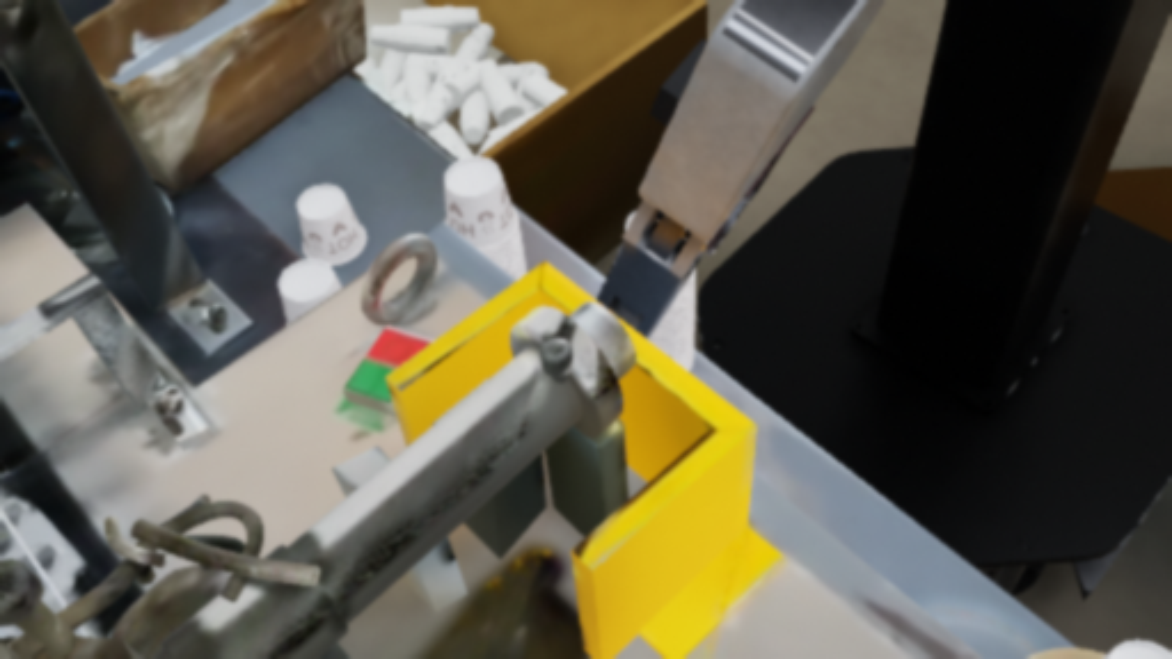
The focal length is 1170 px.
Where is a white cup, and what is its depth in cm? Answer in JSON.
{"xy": [326, 207], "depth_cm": 83.7}
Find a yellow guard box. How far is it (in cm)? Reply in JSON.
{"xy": [694, 573], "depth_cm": 48.0}
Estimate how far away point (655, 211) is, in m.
0.557
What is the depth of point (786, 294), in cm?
134.3
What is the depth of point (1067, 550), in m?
1.128
